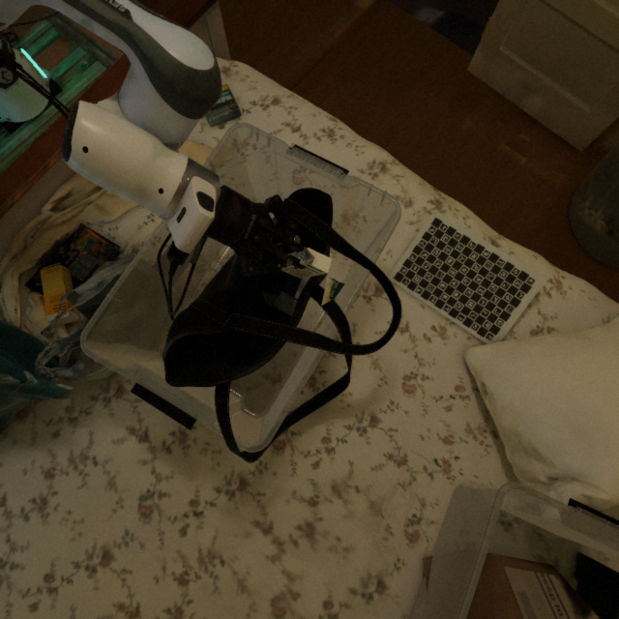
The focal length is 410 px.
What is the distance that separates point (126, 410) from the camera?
93.7 centimetres

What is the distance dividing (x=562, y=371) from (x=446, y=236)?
0.390 m

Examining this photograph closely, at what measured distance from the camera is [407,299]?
1002 millimetres

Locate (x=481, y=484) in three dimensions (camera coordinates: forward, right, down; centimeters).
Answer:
(90.1, 38.2, 38.8)

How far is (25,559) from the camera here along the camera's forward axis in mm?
863

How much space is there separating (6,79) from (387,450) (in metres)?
1.182

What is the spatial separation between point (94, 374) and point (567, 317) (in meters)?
1.108

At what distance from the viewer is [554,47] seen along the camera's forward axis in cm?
171.3

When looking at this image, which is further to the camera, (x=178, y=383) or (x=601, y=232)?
(x=601, y=232)

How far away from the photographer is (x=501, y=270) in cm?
96.3

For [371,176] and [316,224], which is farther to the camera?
[371,176]

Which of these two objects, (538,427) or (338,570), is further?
(338,570)

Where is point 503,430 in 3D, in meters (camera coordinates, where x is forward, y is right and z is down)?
(0.858, 0.410, 0.257)

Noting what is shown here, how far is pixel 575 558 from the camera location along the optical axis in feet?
2.855

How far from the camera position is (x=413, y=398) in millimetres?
949

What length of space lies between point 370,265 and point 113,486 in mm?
741

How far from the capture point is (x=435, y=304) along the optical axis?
99.1 centimetres
